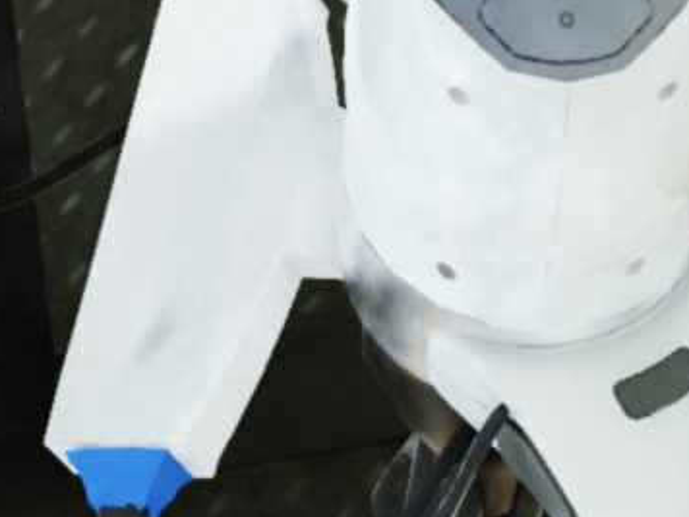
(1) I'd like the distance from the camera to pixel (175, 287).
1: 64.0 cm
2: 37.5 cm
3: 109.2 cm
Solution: 3
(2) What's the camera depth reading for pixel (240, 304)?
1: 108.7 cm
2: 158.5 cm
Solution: 1
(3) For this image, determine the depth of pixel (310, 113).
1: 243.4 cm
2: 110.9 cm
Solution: 2
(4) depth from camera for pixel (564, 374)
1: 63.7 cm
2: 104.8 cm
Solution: 2
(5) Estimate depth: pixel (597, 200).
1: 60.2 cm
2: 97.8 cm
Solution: 2
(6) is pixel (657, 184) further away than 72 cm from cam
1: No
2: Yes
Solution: 2
